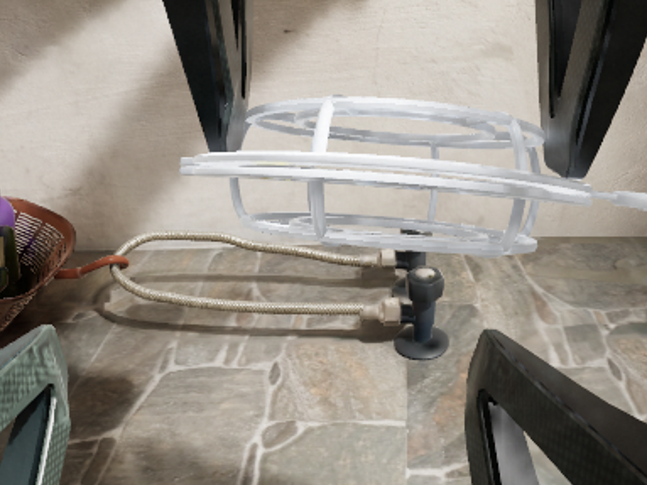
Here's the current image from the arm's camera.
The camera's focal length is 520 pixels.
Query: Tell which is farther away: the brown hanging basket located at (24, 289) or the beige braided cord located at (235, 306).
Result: brown hanging basket
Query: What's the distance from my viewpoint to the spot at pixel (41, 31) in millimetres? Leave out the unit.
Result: 530
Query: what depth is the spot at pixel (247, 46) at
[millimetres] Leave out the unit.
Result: 106
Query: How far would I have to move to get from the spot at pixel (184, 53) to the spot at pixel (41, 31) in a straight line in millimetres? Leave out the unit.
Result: 589
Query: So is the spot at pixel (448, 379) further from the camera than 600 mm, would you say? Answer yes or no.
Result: No
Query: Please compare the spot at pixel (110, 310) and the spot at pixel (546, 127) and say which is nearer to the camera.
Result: spot at pixel (546, 127)
